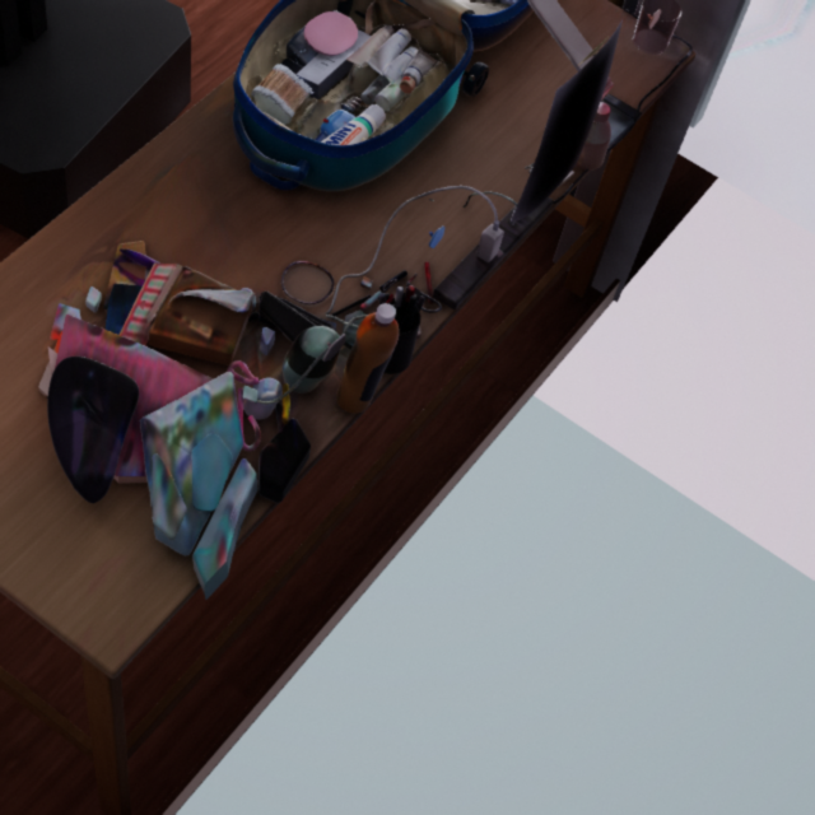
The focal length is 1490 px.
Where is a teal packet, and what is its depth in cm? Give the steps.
Pixel: (210, 576)
Edge pixels: (208, 523), (239, 533)
Apparent size = √((239 - 208)² + (533 - 523)²) = 33 px
True size ≈ 4.7 cm
Distance from the camera = focal length · true size / apparent size = 1490 · 4.7 / 33 = 212.2 cm
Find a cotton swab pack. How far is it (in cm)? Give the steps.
Pixel: (274, 98)
Edge pixels: (263, 80), (297, 108)
Apparent size = √((297 - 263)² + (108 - 80)²) = 44 px
True size ≈ 7.3 cm
Distance from the camera = focal length · true size / apparent size = 1490 · 7.3 / 44 = 247.2 cm
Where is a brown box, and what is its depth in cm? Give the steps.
Pixel: (198, 311)
Edge pixels: (163, 303), (241, 335)
Apparent size = √((241 - 163)² + (335 - 303)²) = 84 px
True size ≈ 12.6 cm
Distance from the camera = focal length · true size / apparent size = 1490 · 12.6 / 84 = 223.5 cm
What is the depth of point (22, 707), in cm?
268.3
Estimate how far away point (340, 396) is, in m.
2.21
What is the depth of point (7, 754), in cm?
263.2
